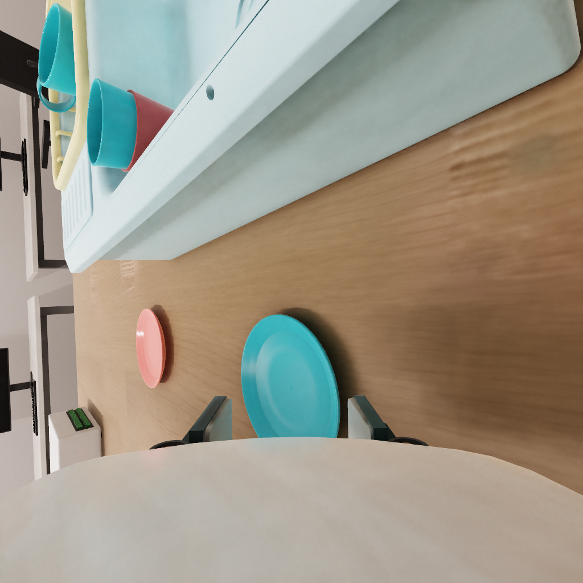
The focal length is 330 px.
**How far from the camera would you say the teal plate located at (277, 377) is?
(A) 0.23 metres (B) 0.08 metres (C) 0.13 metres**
A

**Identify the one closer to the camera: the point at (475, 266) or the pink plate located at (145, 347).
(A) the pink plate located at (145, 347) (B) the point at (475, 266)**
B

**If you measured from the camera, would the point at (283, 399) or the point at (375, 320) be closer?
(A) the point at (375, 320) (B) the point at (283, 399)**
A

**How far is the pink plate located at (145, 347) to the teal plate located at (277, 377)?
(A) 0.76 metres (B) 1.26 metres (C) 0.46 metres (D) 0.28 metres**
D

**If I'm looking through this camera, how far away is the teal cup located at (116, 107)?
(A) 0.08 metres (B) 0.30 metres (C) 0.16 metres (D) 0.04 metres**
C

